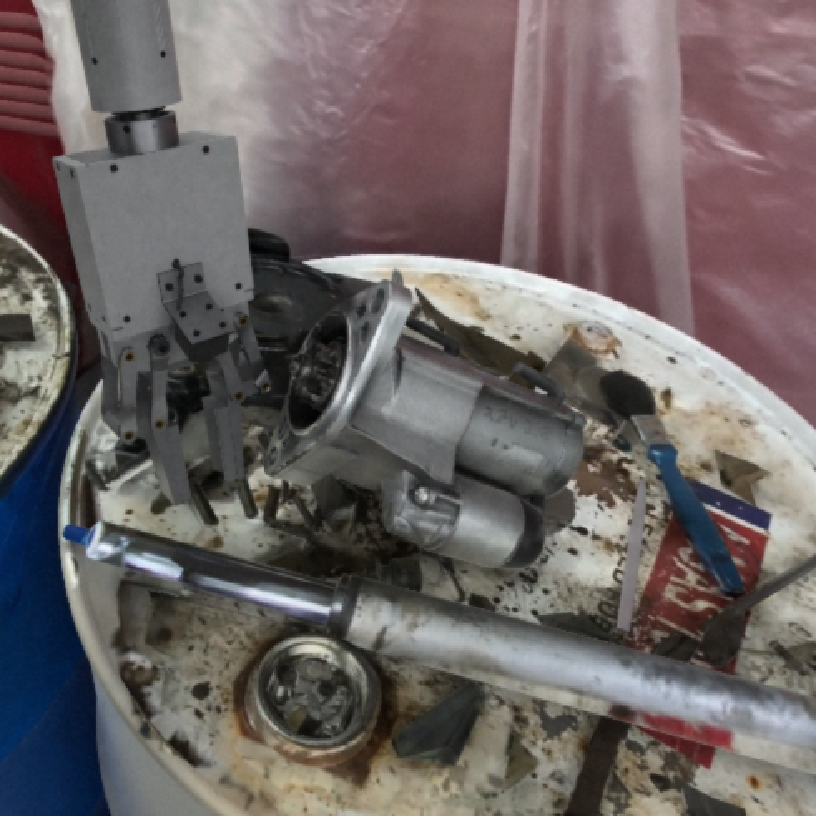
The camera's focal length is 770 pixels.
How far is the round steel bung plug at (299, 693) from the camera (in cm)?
42.4
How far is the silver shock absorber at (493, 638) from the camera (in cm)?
42.9
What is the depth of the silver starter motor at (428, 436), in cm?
47.6
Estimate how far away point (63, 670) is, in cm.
72.5
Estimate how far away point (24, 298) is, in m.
0.708
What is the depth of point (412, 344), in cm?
47.0
